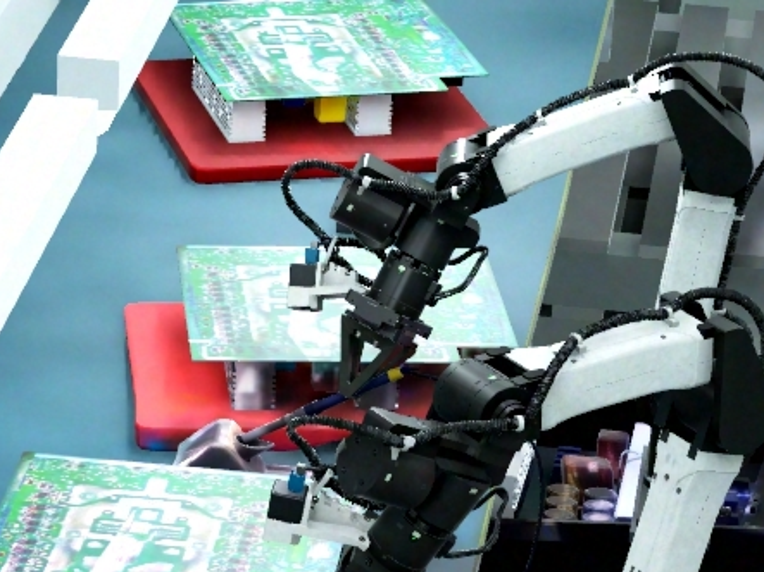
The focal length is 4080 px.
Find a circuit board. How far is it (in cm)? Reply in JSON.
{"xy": [271, 45], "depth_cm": 509.3}
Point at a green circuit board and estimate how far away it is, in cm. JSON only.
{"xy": [109, 543], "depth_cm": 383.3}
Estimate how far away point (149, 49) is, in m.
2.97
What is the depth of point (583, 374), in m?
3.37
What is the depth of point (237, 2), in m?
5.24
